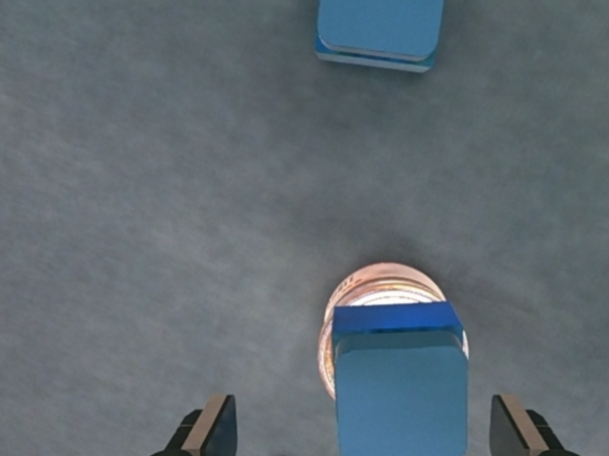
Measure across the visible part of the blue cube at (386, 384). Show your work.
True span ≈ 5.9 cm
Edges: (334, 387), (467, 380)
Span in pixels = √((467 − 334)² + (387 − 380)²) = 133 px
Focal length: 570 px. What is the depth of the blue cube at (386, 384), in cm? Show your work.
Distance from the camera = focal length × true span / span in pixels = 570 × 5.9 / 133 = 25.3 cm
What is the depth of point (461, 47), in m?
0.328
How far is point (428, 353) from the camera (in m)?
0.247
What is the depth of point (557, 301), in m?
0.373
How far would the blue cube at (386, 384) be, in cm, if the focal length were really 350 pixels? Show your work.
Distance from the camera = focal length × true span / span in pixels = 350 × 5.9 / 133 = 15.5 cm
